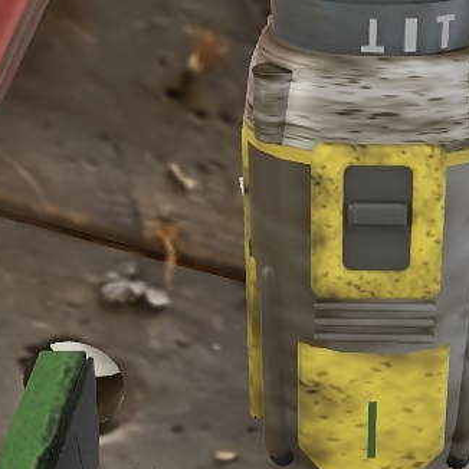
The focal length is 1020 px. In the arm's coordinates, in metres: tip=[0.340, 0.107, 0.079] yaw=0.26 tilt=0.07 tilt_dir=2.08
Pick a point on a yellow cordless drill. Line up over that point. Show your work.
Yellow cordless drill: at (404, 49)
Where the gripper would land: (369, 283)
Error right in the picture ≈ 0.006 m
Error up in the picture ≈ 0.045 m
Picture right, in the arm's axes = (cos(yaw), sin(yaw)) = (cos(0.26), sin(0.26)) = (0.966, 0.257)
Picture up, in the arm's axes = (-sin(yaw), cos(yaw)) = (-0.257, 0.966)
Move = error right * picture right + error up * picture up = 0.006 * (0.966, 0.257) + 0.045 * (-0.257, 0.966) = (-0.006, 0.045) m
Goal = tip + move = (0.340, 0.107) + (-0.006, 0.045) = (0.334, 0.152) m
Length of the move = sqrt((-0.006)^2 + 0.045^2) = 0.045 m
Lined up already (within 0.02 m)? 0.045 >= 0.02, so no
